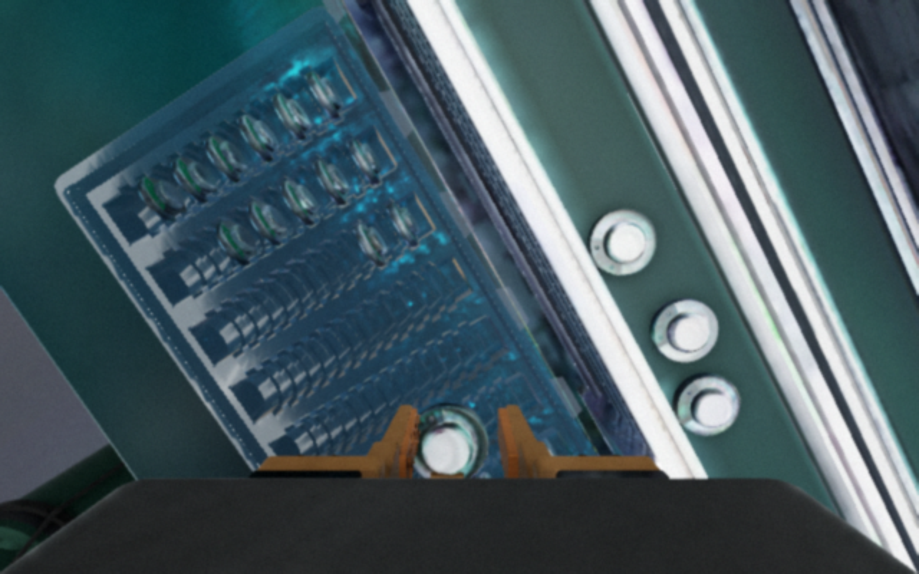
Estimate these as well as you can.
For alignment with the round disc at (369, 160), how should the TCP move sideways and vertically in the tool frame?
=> Left: 5.7 cm, then up: 11.2 cm.
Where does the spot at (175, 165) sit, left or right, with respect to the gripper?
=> Left.
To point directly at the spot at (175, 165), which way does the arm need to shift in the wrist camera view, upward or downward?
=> Up.
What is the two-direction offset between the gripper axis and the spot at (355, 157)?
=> Left: 6.4 cm, then up: 11.3 cm.
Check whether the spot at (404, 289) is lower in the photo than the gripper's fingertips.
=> No.
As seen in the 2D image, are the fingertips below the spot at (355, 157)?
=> Yes.
